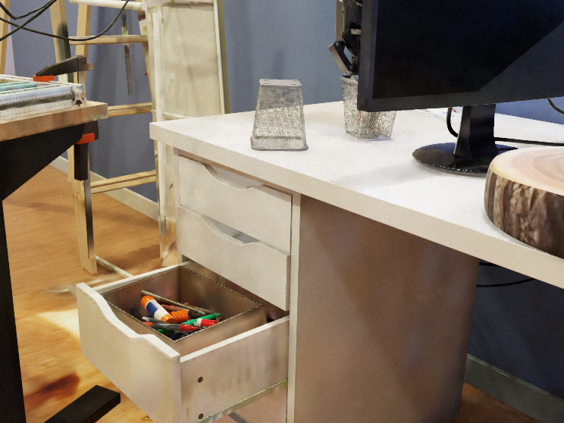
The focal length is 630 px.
Q1. what is distance of the gray mesh pen holder at (352, 134) to the camera
A1. 117.7cm.

Q2. Distance of the black cable at (512, 140) from the lens?
A2. 110.0cm.

Q3. When you look at this photo, can you tell me which of the two, the closed drawer at (262, 272) or the surface at (502, 406), is positioned farther away from the camera that took it?
A3. The surface at (502, 406).

Q4. Camera distance of the surface at (525, 114)?
A4. 146.5cm.

Q5. At what distance from the camera does the surface at (380, 226) appear?
A5. 115.2cm.

Q6. What distance separates the surface at (363, 296) from the camera?
A6. 117.3cm.

Q7. Please tell me whether the surface at (500, 216) or the surface at (523, 358) is farther from the camera.
A7. The surface at (523, 358).

Q8. how far away is the surface at (157, 239) from the camera in this shot
A8. 265.1cm.

